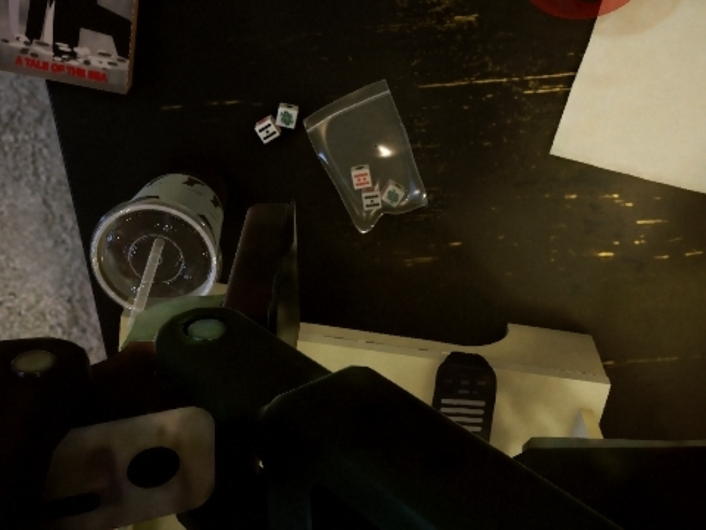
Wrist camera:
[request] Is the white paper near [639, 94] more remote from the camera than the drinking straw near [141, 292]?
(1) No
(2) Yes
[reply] (2)
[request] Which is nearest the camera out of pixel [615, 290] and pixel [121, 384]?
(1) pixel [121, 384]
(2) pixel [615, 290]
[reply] (1)
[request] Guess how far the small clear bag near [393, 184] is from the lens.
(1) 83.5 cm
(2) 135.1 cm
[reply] (1)
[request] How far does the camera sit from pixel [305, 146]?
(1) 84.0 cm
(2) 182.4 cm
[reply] (1)
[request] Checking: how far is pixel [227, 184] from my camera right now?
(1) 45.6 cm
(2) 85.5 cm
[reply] (2)
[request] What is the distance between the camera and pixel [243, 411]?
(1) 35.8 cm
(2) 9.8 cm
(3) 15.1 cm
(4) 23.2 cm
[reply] (2)
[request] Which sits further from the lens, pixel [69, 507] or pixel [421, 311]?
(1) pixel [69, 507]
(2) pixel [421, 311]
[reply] (2)
